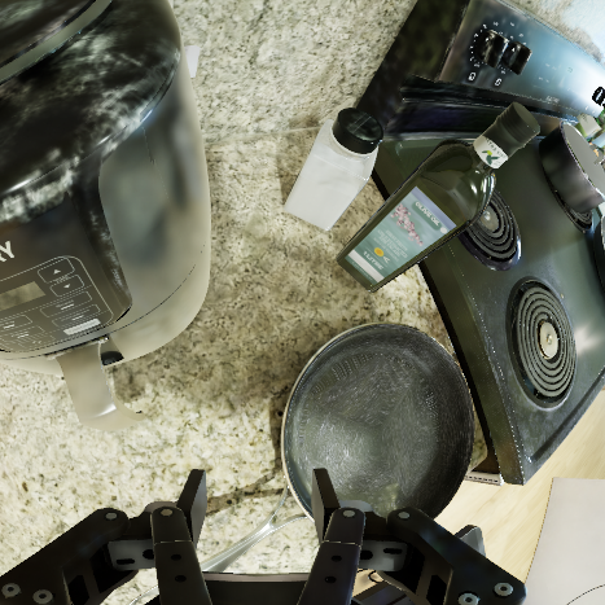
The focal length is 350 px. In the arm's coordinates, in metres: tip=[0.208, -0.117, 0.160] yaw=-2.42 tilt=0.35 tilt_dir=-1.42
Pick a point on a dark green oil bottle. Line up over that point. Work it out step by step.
Dark green oil bottle: pixel (393, 236)
Where the gripper would land: (219, 439)
Gap right in the image ≈ 0.167 m
Gap up in the image ≈ 0.210 m
Image right, in the arm's axes = (cos(yaw), sin(yaw)) = (cos(-2.42), sin(-2.42)) = (-0.751, -0.661)
Image up, in the arm's axes = (-sin(yaw), cos(yaw)) = (0.661, -0.751)
Move = gap right × image right + gap up × image up = 0.167 × (-0.751, -0.661) + 0.210 × (0.661, -0.751) = (0.013, -0.268) m
New position = tip + move = (0.208, -0.117) + (0.013, -0.268) = (0.221, -0.385) m
Length of the move = √(0.013² + (-0.268)²) = 0.268 m
Lined up before moving (within 0.02 m)? 0.268 ≥ 0.02, so no
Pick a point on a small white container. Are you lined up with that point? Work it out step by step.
Small white container: pixel (314, 194)
Where the gripper would land: (219, 439)
Gap right in the image ≈ 0.101 m
Gap up in the image ≈ 0.287 m
Image right, in the arm's axes = (cos(yaw), sin(yaw)) = (cos(-2.42), sin(-2.42)) = (-0.751, -0.661)
Image up, in the arm's axes = (-sin(yaw), cos(yaw)) = (0.661, -0.751)
Move = gap right × image right + gap up × image up = 0.101 × (-0.751, -0.661) + 0.287 × (0.661, -0.751) = (0.114, -0.282) m
New position = tip + move = (0.208, -0.117) + (0.114, -0.282) = (0.322, -0.399) m
Length of the move = √(0.114² + (-0.282)²) = 0.304 m
Lined up (within 0.02 m)? 0.304 ≥ 0.02, so no
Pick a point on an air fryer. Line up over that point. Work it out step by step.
Air fryer: pixel (87, 391)
Where the gripper would land: (219, 439)
Gap right in the image ≈ -0.105 m
Gap up in the image ≈ 0.043 m
Image right, in the arm's axes = (cos(yaw), sin(yaw)) = (cos(-2.42), sin(-2.42)) = (-0.751, -0.661)
Image up, in the arm's axes = (-sin(yaw), cos(yaw)) = (0.661, -0.751)
Move = gap right × image right + gap up × image up = -0.105 × (-0.751, -0.661) + 0.043 × (0.661, -0.751) = (0.107, 0.037) m
New position = tip + move = (0.208, -0.117) + (0.107, 0.037) = (0.315, -0.080) m
Length of the move = √(0.107² + 0.037²) = 0.113 m
Lined up before moving (within 0.02 m)? 0.113 ≥ 0.02, so no
